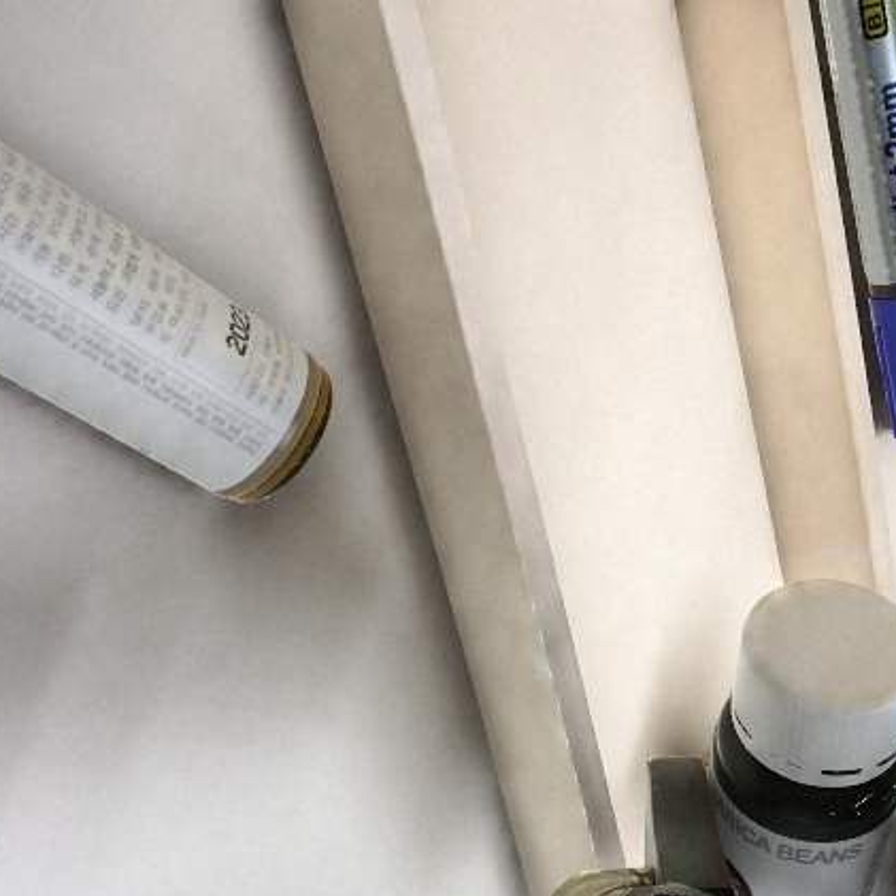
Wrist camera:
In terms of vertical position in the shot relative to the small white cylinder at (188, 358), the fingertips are further down.
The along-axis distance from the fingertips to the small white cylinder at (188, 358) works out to 0.8 centimeters.
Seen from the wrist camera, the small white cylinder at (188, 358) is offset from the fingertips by 7.7 centimeters to the left.
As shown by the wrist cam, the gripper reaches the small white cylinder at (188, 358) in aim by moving up.
